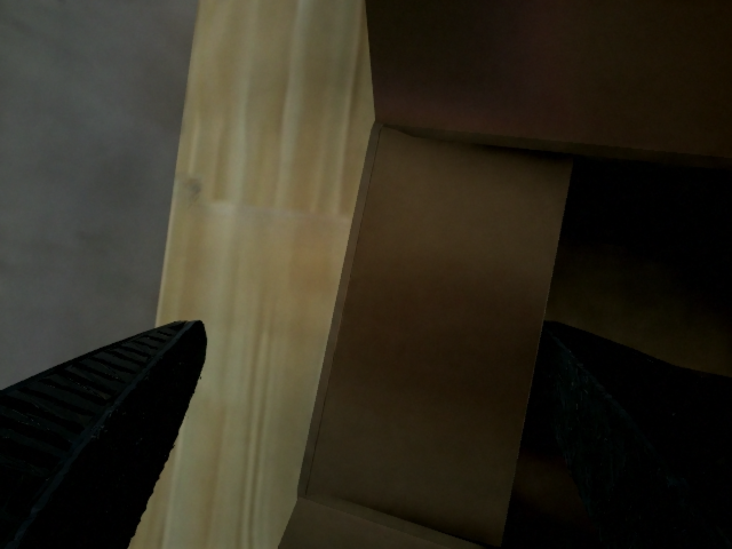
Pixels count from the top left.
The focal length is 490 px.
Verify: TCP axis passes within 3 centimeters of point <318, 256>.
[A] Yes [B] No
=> B
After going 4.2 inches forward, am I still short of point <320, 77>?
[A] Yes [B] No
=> A
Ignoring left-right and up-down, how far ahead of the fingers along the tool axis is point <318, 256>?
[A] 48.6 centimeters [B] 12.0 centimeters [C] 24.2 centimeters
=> B
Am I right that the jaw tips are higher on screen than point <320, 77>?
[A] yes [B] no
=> B
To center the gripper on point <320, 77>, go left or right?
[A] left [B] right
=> A
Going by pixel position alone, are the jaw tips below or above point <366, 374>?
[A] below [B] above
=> B
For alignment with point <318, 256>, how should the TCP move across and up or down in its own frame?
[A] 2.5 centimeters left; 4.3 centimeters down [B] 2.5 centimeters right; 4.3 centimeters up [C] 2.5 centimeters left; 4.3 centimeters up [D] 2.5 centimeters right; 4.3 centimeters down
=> A
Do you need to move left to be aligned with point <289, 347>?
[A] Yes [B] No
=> A
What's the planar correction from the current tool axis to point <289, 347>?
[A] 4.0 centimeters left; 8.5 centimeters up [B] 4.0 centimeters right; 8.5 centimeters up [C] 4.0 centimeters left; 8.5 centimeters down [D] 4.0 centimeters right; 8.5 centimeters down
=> C
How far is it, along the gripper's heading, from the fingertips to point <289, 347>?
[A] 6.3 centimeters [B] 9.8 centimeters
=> B
